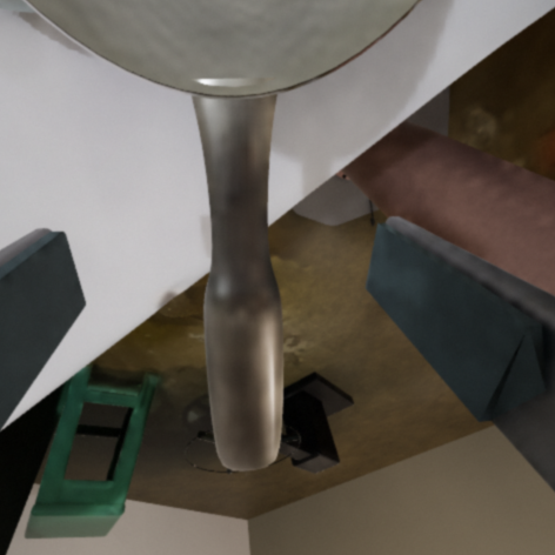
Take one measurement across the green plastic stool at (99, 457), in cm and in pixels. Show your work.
Actual size ≈ 29.6 cm
Opposite edges: (51, 444), (134, 467)
Apparent size = √((134 - 51)² + (467 - 444)²) = 86 px
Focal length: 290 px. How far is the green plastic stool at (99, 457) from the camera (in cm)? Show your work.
Depth = focal length × actual size / apparent size = 290 × 29.6 / 86 = 99.8 cm
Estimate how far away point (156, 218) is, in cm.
14.4
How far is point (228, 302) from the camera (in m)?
0.06
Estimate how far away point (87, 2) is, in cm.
4.6
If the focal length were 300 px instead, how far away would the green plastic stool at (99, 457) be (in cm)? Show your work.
Depth = focal length × actual size / apparent size = 300 × 29.6 / 86 = 103.3 cm
